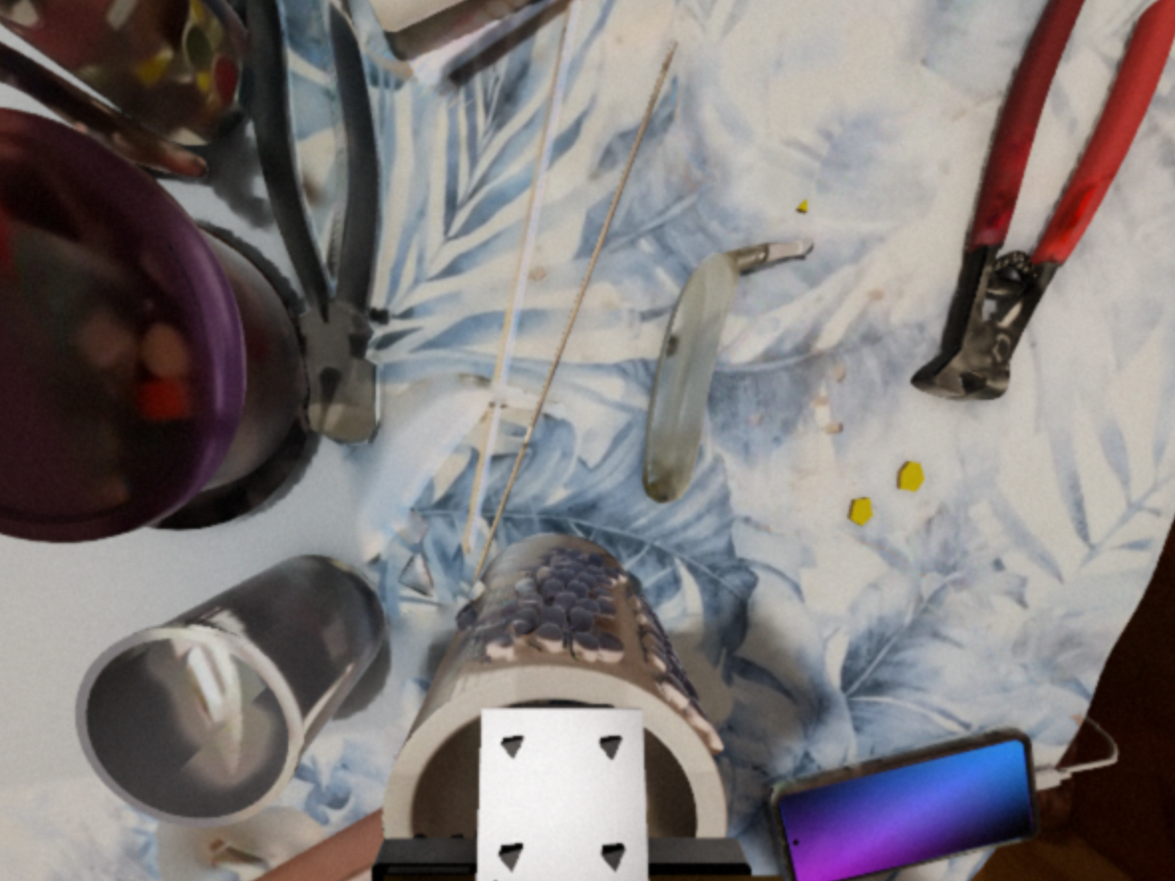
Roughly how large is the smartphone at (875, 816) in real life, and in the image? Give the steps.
Actual size ≈ 15.6 cm
Opposite edges: (777, 839), (1035, 779)
Size in the image = √((1035 - 777)² + (839 - 779)²) = 265 px
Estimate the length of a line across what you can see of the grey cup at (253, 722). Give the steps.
Actual size ≈ 7.9 cm
Opposite edges: (197, 604), (285, 787)
Size in the image = √((285 - 197)² + (787 - 604)²) = 203 px
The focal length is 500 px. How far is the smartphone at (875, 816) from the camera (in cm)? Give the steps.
Depth = focal length × actual size / size in the image = 500 × 15.6 / 265 = 29.4 cm
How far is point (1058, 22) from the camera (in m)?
0.219
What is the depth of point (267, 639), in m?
0.192
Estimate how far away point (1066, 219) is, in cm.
23.6
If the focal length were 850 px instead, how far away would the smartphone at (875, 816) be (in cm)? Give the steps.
Depth = focal length × actual size / size in the image = 850 × 15.6 / 265 = 50.0 cm
